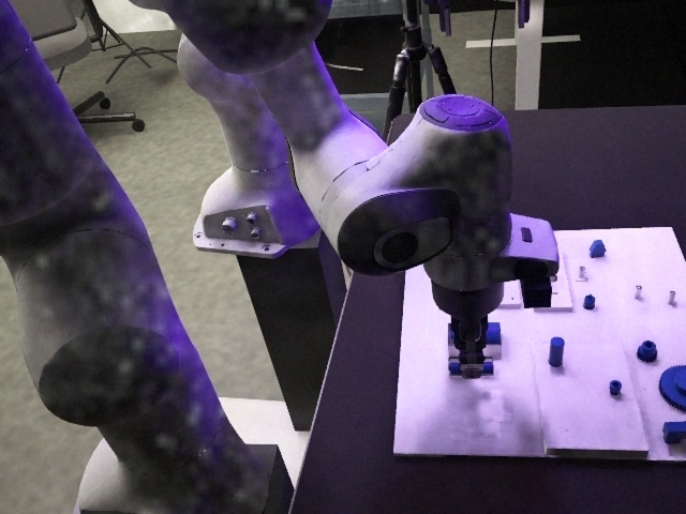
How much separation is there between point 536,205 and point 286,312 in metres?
0.462

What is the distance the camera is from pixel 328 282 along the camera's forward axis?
1.131m

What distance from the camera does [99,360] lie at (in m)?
0.426

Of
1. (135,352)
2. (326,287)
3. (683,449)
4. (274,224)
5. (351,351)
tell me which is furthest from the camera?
(326,287)

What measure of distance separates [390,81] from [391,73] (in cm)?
2.9

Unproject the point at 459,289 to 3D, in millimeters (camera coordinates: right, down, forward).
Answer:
(112, 32, 637)

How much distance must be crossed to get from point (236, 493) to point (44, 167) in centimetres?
41.5

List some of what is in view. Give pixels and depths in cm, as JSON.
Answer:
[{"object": "blue cylinder", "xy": [555, 361], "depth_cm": 78.4}, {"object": "light stand", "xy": [413, 41], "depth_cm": 134.6}]

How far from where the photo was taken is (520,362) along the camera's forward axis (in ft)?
2.686

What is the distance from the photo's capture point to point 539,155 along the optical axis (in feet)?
3.786

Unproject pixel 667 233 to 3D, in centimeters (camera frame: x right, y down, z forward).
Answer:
(46.9, -3.3, 95.2)

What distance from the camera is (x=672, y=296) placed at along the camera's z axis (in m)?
0.842

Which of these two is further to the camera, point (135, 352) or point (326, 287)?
point (326, 287)

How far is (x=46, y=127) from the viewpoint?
41.2 cm

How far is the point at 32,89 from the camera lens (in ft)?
1.314

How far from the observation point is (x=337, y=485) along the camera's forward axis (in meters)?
0.737

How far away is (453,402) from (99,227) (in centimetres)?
47.0

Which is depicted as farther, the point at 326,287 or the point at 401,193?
the point at 326,287
